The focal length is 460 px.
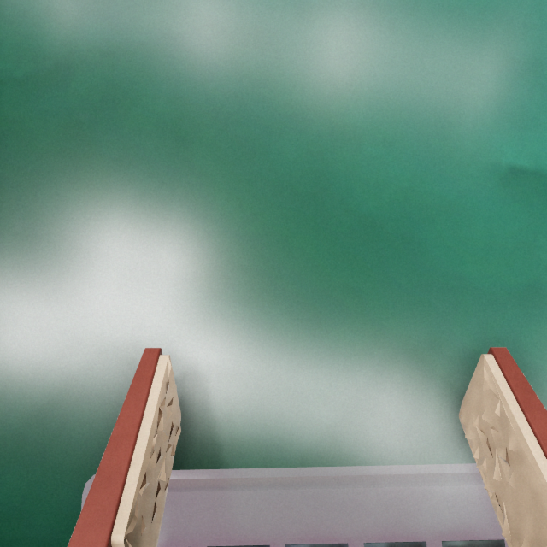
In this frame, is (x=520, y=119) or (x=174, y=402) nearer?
(x=174, y=402)

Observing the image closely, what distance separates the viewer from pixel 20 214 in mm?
126

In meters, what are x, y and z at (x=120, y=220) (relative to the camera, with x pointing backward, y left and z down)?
(-0.126, 0.041, -0.014)

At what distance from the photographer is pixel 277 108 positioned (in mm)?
133

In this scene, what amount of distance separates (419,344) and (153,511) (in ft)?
0.238

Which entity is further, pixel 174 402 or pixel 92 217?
pixel 92 217

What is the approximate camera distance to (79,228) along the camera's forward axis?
4.92 inches

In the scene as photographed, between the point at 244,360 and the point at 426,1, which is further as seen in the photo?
the point at 426,1

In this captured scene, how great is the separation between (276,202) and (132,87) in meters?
0.054

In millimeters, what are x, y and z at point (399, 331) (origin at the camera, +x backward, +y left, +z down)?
(-119, -32, 15)

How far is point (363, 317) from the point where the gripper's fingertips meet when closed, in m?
0.023

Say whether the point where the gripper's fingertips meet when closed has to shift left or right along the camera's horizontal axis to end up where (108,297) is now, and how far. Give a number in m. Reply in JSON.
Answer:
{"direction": "left", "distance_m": 0.054}

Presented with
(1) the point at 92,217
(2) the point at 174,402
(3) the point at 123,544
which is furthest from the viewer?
(1) the point at 92,217

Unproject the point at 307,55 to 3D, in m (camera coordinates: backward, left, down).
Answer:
(-0.136, -0.010, -0.064)

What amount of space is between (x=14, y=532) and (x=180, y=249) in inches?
3.06

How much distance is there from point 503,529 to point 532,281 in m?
0.062

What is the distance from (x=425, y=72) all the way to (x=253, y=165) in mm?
58

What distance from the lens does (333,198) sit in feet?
0.417

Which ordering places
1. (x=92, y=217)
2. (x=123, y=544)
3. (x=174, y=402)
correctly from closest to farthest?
(x=123, y=544) → (x=174, y=402) → (x=92, y=217)

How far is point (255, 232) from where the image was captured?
12.5 cm

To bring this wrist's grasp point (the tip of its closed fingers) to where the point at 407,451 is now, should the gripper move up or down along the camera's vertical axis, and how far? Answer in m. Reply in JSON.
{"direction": "down", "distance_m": 0.017}

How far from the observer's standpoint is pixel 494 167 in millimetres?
129

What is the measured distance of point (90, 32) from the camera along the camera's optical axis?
0.138 meters

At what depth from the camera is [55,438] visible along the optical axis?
11.4cm

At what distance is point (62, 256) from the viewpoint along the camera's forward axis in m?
0.123

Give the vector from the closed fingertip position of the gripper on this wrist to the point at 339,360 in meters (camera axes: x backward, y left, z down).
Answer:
(-0.010, -0.005, -0.004)
